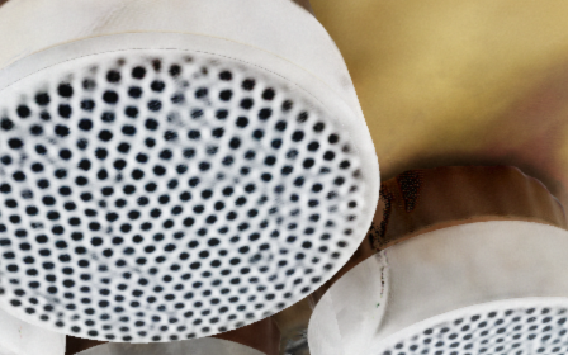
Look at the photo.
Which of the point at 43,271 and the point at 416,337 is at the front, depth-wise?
The point at 43,271 sits closer.
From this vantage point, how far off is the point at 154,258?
It's roughly 14.7 cm from the lens.
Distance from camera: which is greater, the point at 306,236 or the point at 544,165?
I'd go with the point at 544,165.
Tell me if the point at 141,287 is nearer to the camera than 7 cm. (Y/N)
N.
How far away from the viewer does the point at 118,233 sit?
The point at 118,233 sits about 14.0 cm away.
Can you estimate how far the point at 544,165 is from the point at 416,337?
6.9 cm or so.
